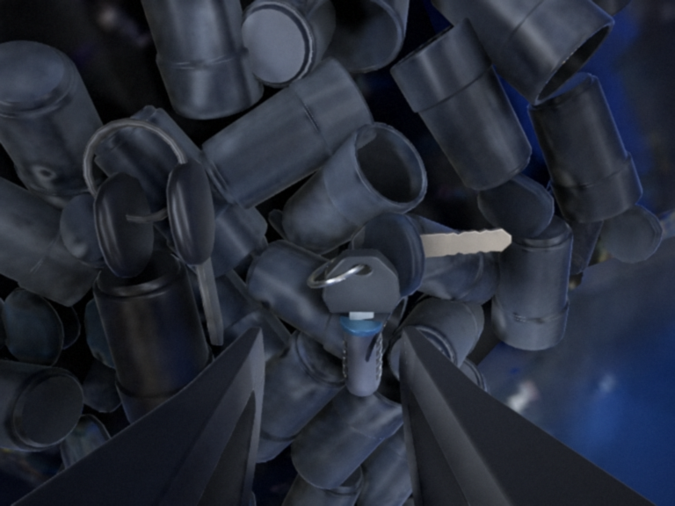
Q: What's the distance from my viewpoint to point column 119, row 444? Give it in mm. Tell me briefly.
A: From the viewpoint of this photo, point column 119, row 444 is 62 millimeters away.
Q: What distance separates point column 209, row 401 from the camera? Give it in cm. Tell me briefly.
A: Along the camera's viewing axis, point column 209, row 401 is 7.4 centimeters out.
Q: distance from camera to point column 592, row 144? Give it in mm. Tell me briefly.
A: The z-distance from the camera to point column 592, row 144 is 145 millimeters.
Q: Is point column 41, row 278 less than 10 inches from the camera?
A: yes
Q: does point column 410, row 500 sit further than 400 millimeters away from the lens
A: no
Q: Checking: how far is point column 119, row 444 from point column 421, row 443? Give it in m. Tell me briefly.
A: The straight-line distance between point column 119, row 444 and point column 421, row 443 is 0.060 meters.
